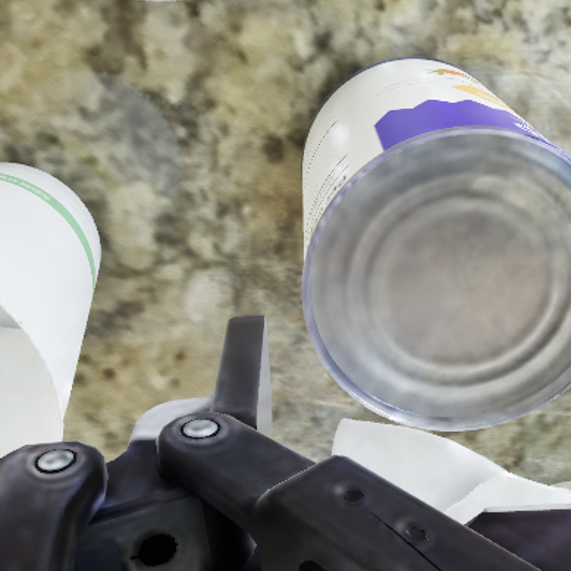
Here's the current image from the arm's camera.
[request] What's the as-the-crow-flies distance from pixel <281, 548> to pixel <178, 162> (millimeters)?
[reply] approx. 215mm
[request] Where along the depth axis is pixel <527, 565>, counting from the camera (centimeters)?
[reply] approx. 7.8cm
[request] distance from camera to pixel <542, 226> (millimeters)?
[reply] approx. 186mm
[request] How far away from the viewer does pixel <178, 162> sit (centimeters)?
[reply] approx. 29.3cm
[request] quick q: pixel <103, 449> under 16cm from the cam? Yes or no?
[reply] no
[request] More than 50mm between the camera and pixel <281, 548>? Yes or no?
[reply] yes
